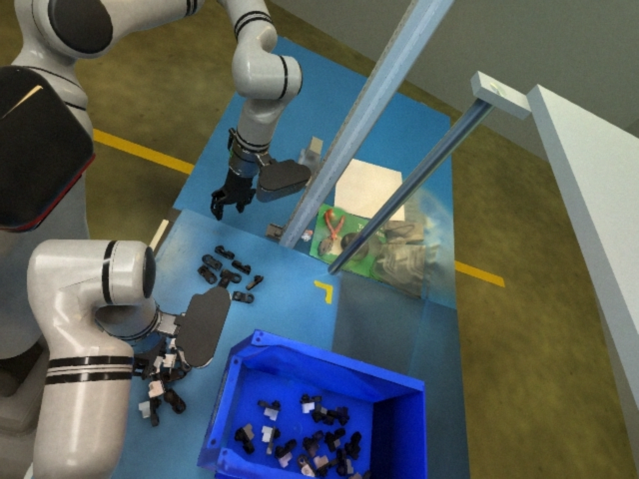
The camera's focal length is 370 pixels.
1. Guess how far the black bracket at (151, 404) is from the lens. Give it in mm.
623mm
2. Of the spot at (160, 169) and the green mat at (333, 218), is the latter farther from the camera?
nope
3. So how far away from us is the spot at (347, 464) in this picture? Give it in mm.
695mm
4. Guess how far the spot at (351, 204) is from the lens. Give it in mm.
1087mm
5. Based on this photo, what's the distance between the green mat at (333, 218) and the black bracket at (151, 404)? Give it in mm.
622mm
